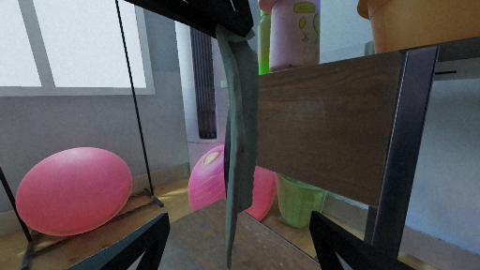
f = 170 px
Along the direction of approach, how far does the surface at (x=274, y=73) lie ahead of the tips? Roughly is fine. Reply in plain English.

Something like 27 cm.

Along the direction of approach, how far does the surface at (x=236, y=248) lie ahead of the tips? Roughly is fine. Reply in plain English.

Something like 15 cm.

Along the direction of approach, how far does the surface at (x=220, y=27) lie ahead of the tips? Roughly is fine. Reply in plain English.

Something like 4 cm.

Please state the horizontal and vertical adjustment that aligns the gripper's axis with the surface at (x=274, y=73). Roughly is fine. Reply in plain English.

To line the gripper up with the surface at (x=274, y=73) in its own frame, it should move 7 cm right and 10 cm up.

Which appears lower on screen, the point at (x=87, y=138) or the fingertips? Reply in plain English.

In the picture, the fingertips appear lower than the point at (x=87, y=138).

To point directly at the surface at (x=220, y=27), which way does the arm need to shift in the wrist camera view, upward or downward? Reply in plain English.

It's up.

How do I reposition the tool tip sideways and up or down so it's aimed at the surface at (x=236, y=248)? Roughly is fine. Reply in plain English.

The move is 1 cm left and 22 cm down.

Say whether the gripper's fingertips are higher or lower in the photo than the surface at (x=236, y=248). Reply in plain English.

The gripper's fingertips are higher in the photo.

